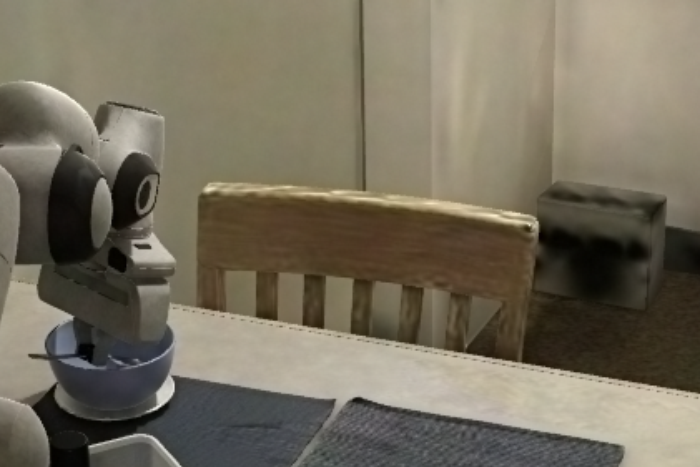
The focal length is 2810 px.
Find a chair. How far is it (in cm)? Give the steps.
Location: (276, 231)
Edges: (197, 234), (530, 289)
Size in pixels = √((530 - 197)² + (289 - 234)²) = 338 px
Real size ≈ 42.1 cm
Depth = focal length · real size / size in pixels = 2810 · 42.1 / 338 = 350.0 cm
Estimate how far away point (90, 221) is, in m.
2.622
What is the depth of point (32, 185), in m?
2.618
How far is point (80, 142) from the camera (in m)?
2.752
